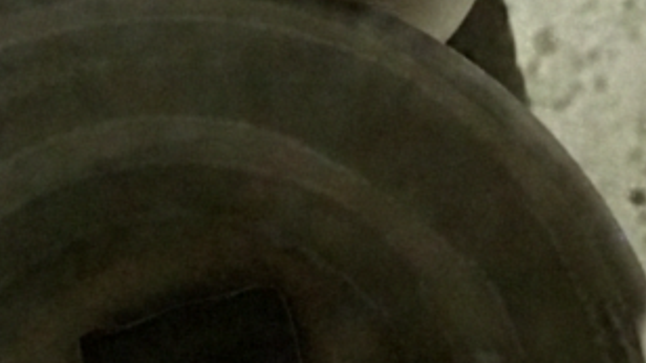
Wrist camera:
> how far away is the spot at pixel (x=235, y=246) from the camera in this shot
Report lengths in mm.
Roughly 289 mm from the viewpoint.
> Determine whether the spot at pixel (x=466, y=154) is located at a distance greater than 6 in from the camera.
Yes
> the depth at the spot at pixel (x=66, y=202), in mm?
That's 280 mm.
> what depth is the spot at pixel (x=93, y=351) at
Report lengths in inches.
Approximately 11 in.
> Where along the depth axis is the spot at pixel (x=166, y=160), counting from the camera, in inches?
It's 11 in away.
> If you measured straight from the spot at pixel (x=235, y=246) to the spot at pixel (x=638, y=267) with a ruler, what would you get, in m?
That's roughly 0.09 m.
